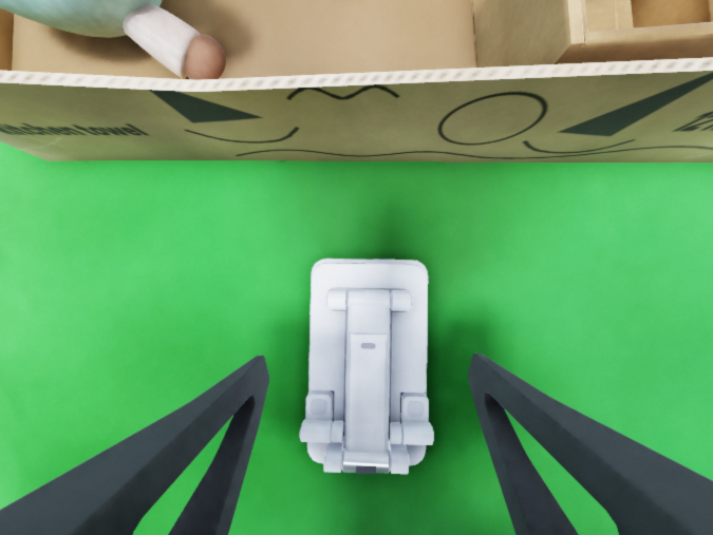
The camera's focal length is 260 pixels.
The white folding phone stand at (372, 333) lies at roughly 5.2 inches from the camera.
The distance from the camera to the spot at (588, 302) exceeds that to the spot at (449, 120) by 1.3 inches.
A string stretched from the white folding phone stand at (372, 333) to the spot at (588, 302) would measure 5.1 inches.
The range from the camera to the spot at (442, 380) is 5.7 inches.
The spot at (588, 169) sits 5.9 inches from the camera.
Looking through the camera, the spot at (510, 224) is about 5.9 inches away.
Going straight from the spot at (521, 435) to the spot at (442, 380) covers 2.2 inches.
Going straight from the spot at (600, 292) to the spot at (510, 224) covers 2.6 inches.
